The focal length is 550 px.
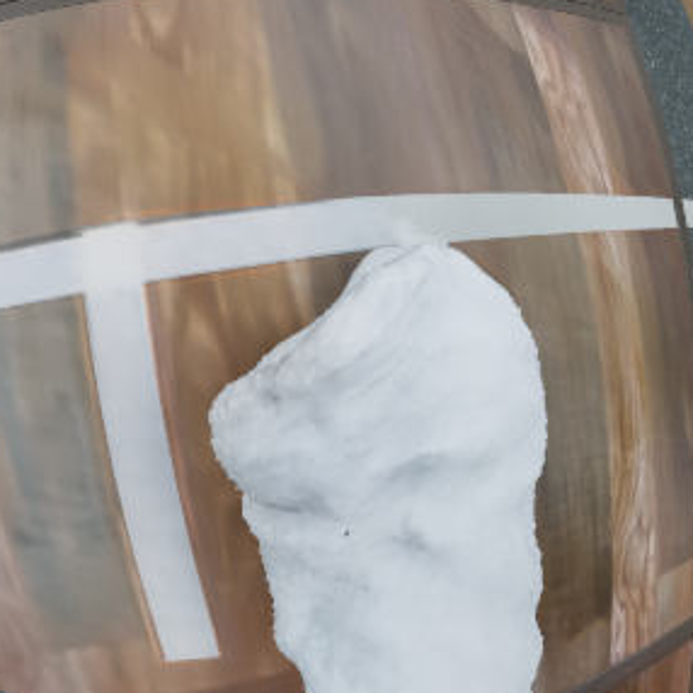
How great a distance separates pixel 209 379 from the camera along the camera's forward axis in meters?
0.235

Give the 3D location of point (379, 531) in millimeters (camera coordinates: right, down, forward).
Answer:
(10, 57, 165)

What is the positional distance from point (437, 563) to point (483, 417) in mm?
48

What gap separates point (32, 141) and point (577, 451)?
0.322m

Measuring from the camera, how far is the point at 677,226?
0.320 m

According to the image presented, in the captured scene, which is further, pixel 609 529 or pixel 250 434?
pixel 609 529

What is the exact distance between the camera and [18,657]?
0.660 ft

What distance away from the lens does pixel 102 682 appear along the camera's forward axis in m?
0.212

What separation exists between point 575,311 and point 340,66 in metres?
0.181

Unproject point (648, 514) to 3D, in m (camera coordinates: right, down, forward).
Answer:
(0.193, 0.104, 0.305)

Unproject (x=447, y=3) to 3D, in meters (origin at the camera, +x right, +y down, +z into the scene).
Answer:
(0.059, -0.200, 0.278)

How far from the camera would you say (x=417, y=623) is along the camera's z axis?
0.527 ft

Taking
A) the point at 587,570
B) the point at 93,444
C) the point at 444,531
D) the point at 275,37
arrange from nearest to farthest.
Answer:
the point at 444,531 < the point at 93,444 < the point at 275,37 < the point at 587,570

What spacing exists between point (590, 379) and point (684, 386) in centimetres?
8.8

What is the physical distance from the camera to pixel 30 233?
0.702ft

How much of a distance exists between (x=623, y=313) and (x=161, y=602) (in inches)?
11.61

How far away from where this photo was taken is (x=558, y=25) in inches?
11.85

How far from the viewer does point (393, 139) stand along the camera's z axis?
0.264 metres

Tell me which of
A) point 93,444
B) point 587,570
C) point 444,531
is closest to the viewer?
point 444,531

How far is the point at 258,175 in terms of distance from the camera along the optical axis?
24.4 cm

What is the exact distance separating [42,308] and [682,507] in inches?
15.43

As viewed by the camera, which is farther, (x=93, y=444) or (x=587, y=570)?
(x=587, y=570)

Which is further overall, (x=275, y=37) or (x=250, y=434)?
(x=275, y=37)
